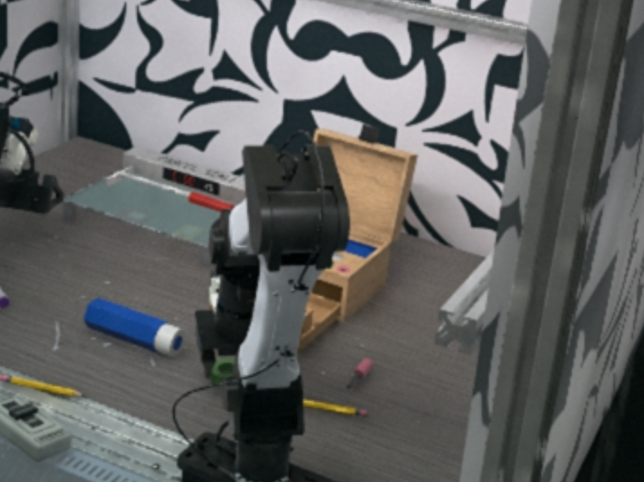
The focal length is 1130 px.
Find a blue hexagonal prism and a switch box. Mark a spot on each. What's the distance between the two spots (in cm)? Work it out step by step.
Blue hexagonal prism: at (107, 311), depth ≈ 161.1 cm
Switch box: at (6, 414), depth ≈ 137.9 cm
Gap across the image ≈ 12.1 cm
Depth gap = 161.1 − 137.9 = 23.2 cm
Distance = √(gap across the image² + depth gap²) = √(12.1² + 23.2²) = 26.2 cm
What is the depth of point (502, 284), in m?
0.848
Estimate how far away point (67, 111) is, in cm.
228.6
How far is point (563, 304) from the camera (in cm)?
79.6
